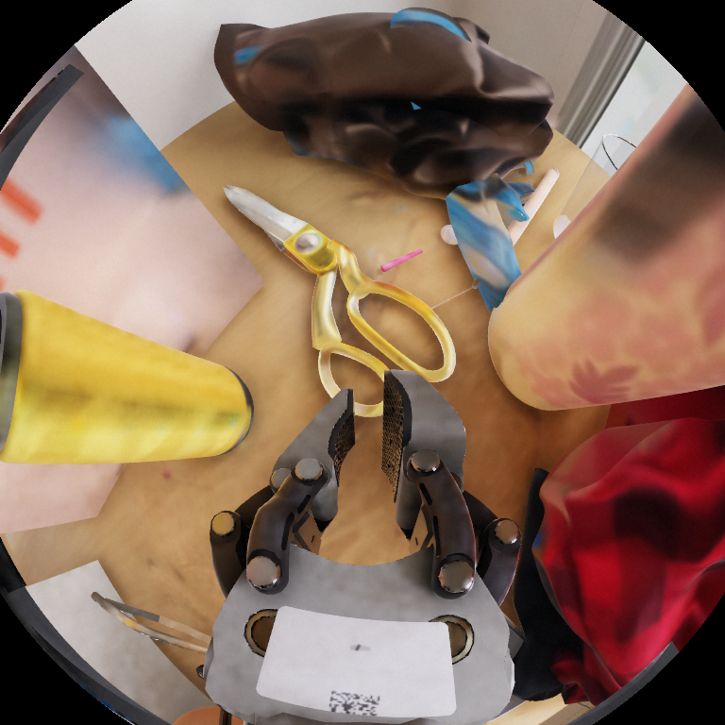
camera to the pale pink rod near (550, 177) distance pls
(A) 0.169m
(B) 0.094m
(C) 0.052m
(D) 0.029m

A

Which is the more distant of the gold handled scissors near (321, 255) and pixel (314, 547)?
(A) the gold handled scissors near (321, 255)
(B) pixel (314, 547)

A

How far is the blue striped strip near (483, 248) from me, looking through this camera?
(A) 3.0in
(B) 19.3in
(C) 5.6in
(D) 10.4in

C

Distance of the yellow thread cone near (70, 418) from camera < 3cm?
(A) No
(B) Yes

A

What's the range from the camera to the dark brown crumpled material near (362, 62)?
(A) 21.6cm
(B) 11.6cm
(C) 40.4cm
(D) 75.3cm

B

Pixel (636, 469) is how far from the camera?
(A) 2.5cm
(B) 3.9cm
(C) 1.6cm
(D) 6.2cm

D

